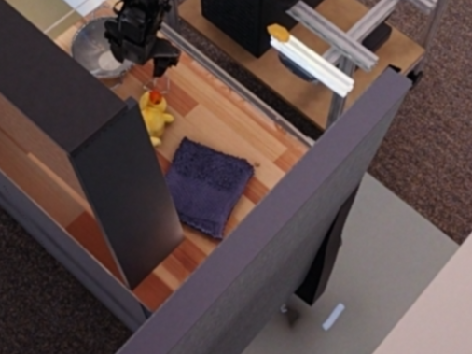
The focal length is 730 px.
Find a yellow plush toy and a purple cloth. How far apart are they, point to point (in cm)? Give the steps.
Yellow plush toy: at (156, 110), depth ~ 95.4 cm
Purple cloth: at (206, 169), depth ~ 94.0 cm
Difference in the image plane ~ 10.2 cm
Depth difference = 95.4 - 94.0 = 1.4 cm
Distance = sqrt(difference in the image plane**2 + depth difference**2) = sqrt(10.2**2 + 1.4**2) = 10.3 cm
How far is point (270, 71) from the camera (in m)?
1.45
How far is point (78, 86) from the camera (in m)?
0.58
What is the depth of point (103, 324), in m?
1.38
